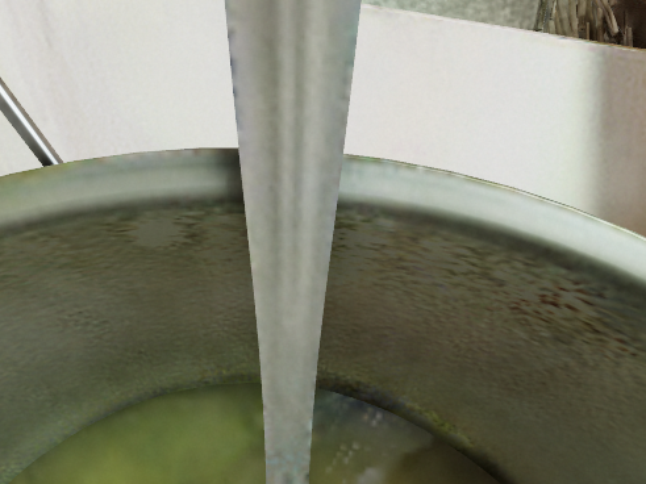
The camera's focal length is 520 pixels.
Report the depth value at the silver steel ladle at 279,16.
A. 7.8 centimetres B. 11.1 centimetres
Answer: A
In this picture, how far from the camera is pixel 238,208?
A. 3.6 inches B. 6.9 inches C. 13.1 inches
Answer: A
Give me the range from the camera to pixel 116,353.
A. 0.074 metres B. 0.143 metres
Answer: B
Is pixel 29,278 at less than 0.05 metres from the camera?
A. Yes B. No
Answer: B
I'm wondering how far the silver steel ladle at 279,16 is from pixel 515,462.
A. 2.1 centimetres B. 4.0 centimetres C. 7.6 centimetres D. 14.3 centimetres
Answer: D
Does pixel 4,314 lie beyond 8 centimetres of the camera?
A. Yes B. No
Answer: A
